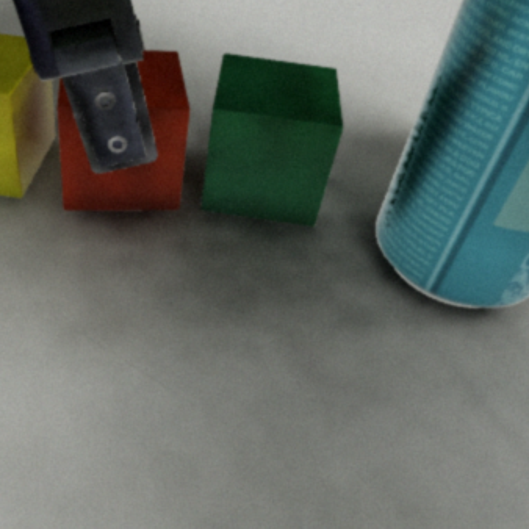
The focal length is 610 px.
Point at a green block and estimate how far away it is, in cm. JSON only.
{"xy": [287, 154], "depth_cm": 23.7}
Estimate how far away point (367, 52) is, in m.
0.397
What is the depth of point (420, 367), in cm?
20.9
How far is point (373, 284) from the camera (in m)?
0.238
